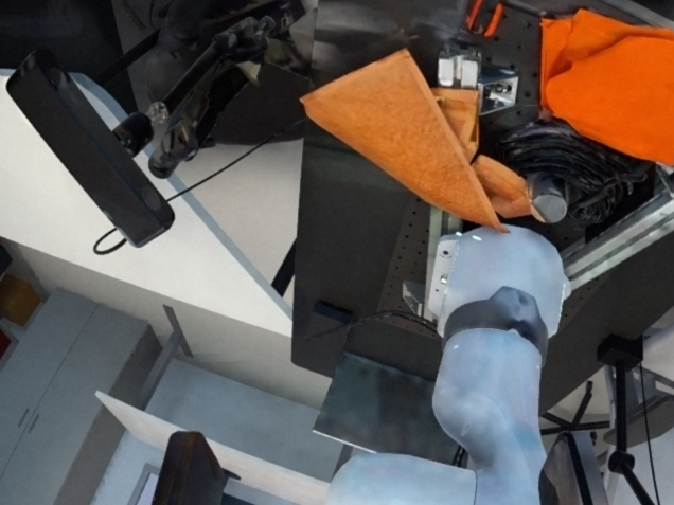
is the coiled black cable at (578, 217) further away than 80 centimetres from cam
True or false? Answer: False
Quick one: depth of point (368, 360)? (Unit: centimetres) A rough figure will do. Write numbers in words. Answer: One hundred four centimetres
How far is the orange cloth at (651, 83) from where the picture was taken? (Unit: centimetres) A rough figure will do. Write numbers in words. Answer: Forty centimetres
Where along the depth axis is point (601, 346), counting from the camera? (Unit: centimetres) A rough figure will do. Write numbers in words. Answer: Seventy-three centimetres
Where along the depth axis is point (440, 169), counting from the camera? (Unit: centimetres) A rough figure will do. Write numbers in words. Answer: Fifty-one centimetres
How far is point (302, 347) from where the picture was taken? (Unit: centimetres) A rough figure will do. Write numbers in words. Answer: One hundred eleven centimetres
In this picture, how far from the camera is point (460, 262)? (Unit: centimetres) A rough figure will do. Write numbers in words. Answer: Fifty-six centimetres
Find the real distance, not the image one, between the orange cloth at (651, 83) and point (500, 447). (Unit: centimetres) A rough figure will do. Write numbers in words. Answer: Thirty-nine centimetres
